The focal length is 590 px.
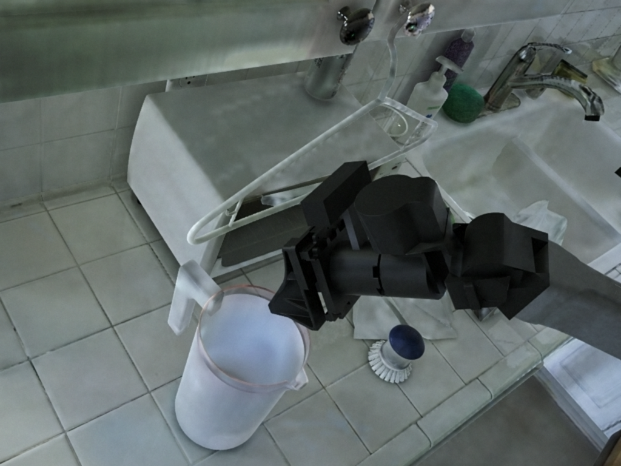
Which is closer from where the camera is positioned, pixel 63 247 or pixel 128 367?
pixel 128 367

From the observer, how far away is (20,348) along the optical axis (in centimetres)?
76.3

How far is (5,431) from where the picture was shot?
2.284 feet

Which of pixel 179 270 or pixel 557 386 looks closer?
pixel 179 270

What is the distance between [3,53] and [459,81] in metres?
1.29

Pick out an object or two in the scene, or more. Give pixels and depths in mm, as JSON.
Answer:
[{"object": "plastic pitcher", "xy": [237, 381], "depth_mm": 610}, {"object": "dish brush", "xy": [391, 366], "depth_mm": 902}, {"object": "clothes hanger", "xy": [394, 59], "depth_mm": 578}, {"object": "soap dispenser bottle", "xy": [423, 98], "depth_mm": 1242}, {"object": "green sponge", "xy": [464, 101], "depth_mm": 1434}]

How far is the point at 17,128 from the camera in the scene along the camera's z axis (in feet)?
2.61

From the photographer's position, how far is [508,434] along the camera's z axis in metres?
2.05

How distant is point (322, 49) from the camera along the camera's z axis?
0.53 m

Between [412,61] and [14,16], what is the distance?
103.5 centimetres

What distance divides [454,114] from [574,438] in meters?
1.38

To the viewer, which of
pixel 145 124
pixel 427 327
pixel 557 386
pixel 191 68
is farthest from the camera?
pixel 557 386

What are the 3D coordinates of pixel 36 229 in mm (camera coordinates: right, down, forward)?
(-408, -6, 882)

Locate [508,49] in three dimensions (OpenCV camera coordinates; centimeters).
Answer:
(50.4, -46.7, 150.8)

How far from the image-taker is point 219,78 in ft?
3.13

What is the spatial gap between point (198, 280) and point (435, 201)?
29.8 centimetres

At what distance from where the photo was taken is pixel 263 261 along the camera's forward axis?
0.99 metres

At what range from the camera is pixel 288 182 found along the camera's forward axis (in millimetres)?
824
